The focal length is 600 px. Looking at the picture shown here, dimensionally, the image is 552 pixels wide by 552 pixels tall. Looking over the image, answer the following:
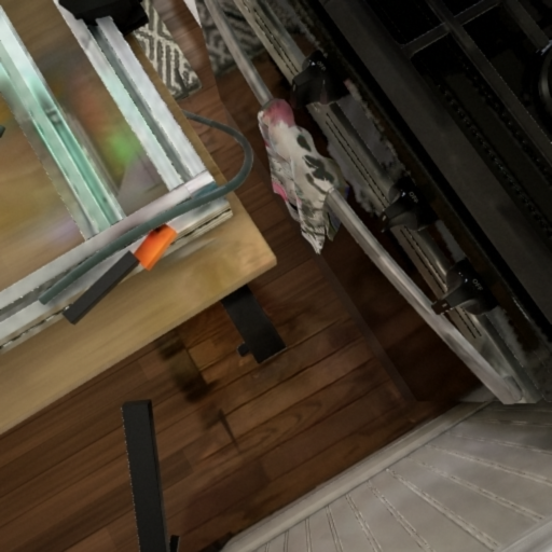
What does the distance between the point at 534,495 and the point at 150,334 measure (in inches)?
15.59

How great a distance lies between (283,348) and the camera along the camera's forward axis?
1244mm

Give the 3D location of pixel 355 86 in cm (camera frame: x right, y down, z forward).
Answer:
(7.0, -16.7, 53.0)

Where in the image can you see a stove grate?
(378, 55)

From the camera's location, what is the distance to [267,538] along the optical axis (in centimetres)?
112.5

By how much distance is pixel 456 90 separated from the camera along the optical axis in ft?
1.72

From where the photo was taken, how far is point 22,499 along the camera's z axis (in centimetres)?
133.1

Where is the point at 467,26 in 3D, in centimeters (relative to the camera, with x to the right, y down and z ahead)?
(17.8, -23.2, 55.7)

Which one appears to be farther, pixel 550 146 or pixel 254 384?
pixel 254 384

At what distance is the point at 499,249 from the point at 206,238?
256 millimetres

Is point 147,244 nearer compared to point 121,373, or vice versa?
point 147,244

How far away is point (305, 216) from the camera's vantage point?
2.515 ft

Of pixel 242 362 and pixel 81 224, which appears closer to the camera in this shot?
pixel 81 224

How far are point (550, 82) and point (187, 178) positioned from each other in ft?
1.07

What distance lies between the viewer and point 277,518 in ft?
4.21

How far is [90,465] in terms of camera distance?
1.34 metres

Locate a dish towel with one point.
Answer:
(309,173)

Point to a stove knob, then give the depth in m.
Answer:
(412, 202), 0.544 m

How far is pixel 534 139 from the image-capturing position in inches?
18.51

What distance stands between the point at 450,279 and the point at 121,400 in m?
1.00
